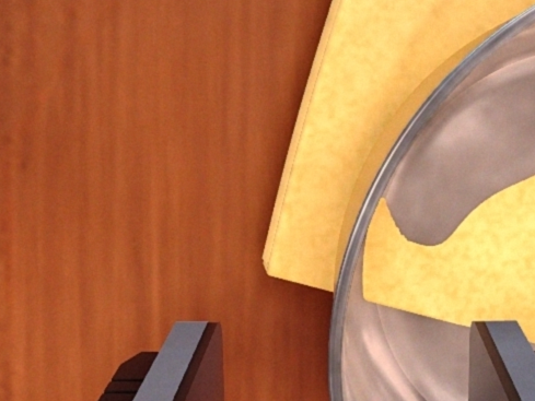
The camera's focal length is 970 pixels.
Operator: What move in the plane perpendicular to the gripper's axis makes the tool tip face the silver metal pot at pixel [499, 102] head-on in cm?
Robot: 2.9 cm to the right, 4.0 cm up
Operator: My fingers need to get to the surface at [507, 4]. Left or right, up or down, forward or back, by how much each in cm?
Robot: 3.0 cm to the right, 5.8 cm up, 4.4 cm forward
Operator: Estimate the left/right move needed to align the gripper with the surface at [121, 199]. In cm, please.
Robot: 4.2 cm to the left
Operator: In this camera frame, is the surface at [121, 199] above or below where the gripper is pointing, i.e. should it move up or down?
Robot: Up
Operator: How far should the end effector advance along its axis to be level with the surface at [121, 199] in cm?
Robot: 3.6 cm
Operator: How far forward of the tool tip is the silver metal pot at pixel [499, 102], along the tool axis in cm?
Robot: 4.3 cm
